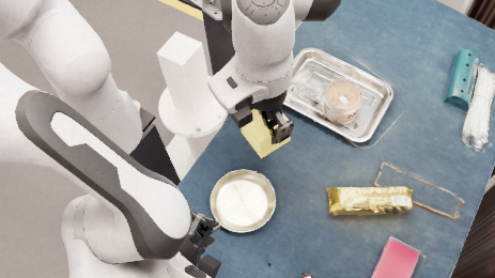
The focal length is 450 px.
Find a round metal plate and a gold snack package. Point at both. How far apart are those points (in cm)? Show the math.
Round metal plate: pixel (237, 206), depth ≈ 90.6 cm
Gold snack package: pixel (385, 204), depth ≈ 86.5 cm
Difference in the image plane ≈ 29.7 cm
Depth difference = 90.6 − 86.5 = 4.1 cm
Straight-line distance = √(difference in the image plane² + depth difference²) = √(29.7² + 4.1²) = 30.0 cm
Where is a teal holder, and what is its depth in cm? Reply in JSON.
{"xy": [461, 98], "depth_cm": 99.3}
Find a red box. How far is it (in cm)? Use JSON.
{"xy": [404, 260], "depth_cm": 84.3}
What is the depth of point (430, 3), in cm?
119.1
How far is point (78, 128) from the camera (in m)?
0.422
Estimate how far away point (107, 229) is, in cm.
48.1
